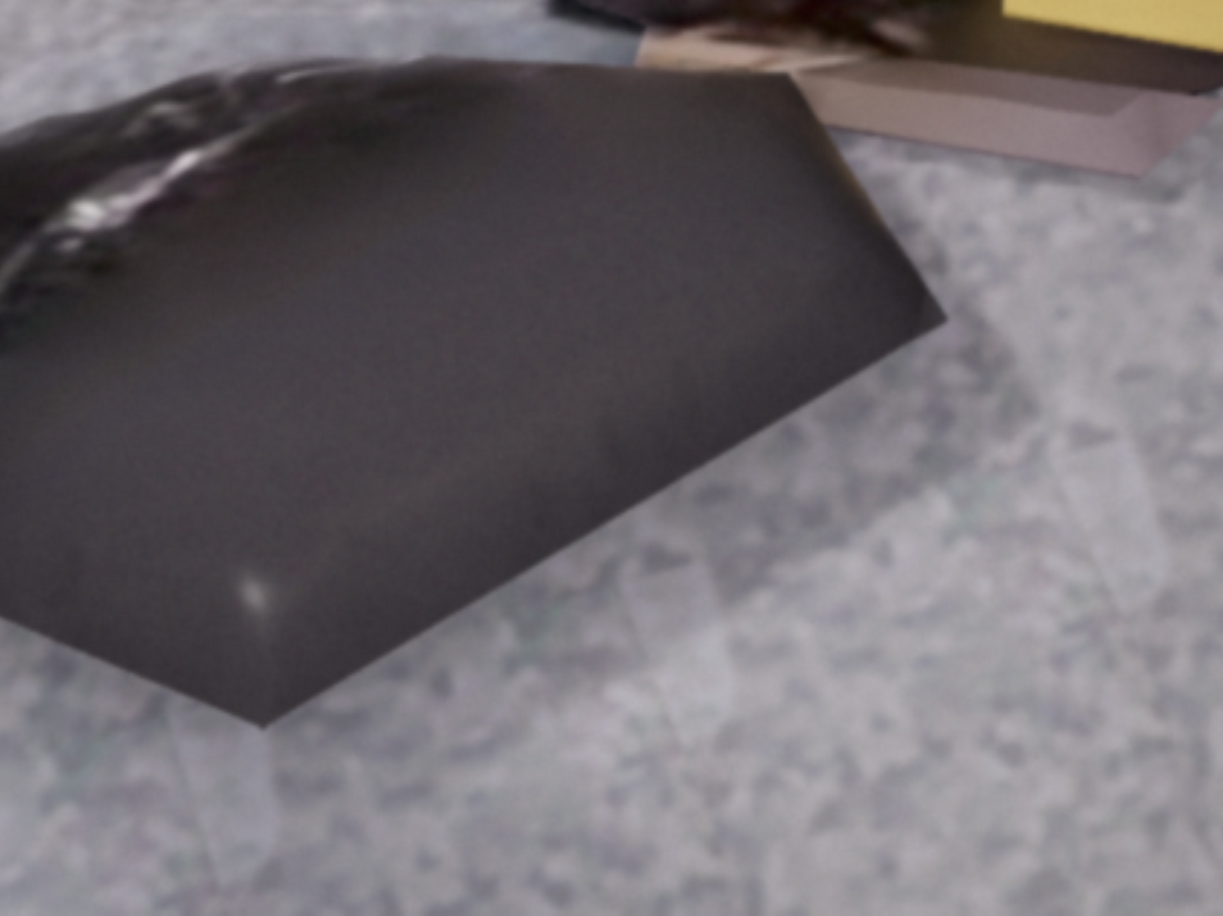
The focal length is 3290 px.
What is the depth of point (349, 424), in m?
0.718
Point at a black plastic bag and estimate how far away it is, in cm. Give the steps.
Position in the image: (262, 291)
Opposite edges: (133, 95), (308, 701)
Size in pixels = sqrt((308 - 133)^2 + (701 - 95)^2) = 631 px
True size ≈ 14.9 cm
Depth = focal length * true size / size in pixels = 3290 * 14.9 / 631 = 77.7 cm
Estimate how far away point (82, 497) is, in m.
0.713
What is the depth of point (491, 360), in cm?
72.8
